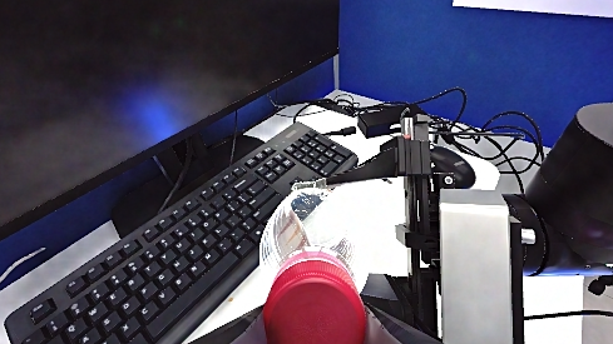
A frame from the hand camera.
Measured point to point, the surface at (283, 150) and the surface at (435, 329) are 12.8 inches apart.
Measured point to point, the surface at (592, 288) and the surface at (87, 189) are 61.9 inches apart.
Measured point to point, the surface at (235, 187) and the surface at (225, 45) are 7.5 inches apart.
Compared with the surface at (87, 189), the surface at (283, 150) is farther from the lens by 7.3 inches.
Comparing how far the surface at (235, 187) and the surface at (592, 288) are from the camera, the farther is the surface at (592, 288).
Of the pair the surface at (524, 195) and the surface at (225, 45), the one farther out is the surface at (225, 45).
